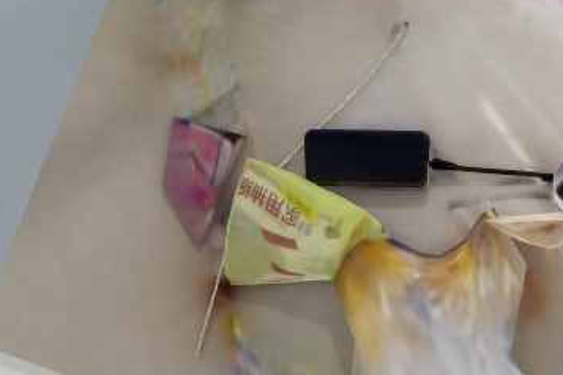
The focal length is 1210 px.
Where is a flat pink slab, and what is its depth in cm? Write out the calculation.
Position in the image: (201, 150)
Opposite edges: (165, 167), (225, 191)
Size in pixels = √((225 − 165)² + (191 − 167)²) = 65 px
Actual size ≈ 9.2 cm
Depth = focal length × actual size / size in pixels = 1210 × 9.2 / 65 = 171.3 cm
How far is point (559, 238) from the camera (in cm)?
133.0
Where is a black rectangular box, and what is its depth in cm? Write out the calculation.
Position in the image: (390, 167)
Opposite edges: (304, 158), (428, 161)
Size in pixels = √((428 − 304)² + (161 − 158)²) = 124 px
Actual size ≈ 16.6 cm
Depth = focal length × actual size / size in pixels = 1210 × 16.6 / 124 = 162.0 cm
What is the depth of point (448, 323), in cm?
147.2
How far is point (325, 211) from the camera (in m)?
1.546
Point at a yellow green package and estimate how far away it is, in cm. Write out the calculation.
Position in the image: (286, 235)
Opposite edges: (286, 281), (320, 187)
Size in pixels = √((320 − 286)² + (281 − 187)²) = 100 px
Actual size ≈ 13.2 cm
Depth = focal length × actual size / size in pixels = 1210 × 13.2 / 100 = 159.7 cm
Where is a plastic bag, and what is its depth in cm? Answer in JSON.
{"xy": [440, 358], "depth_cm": 146.2}
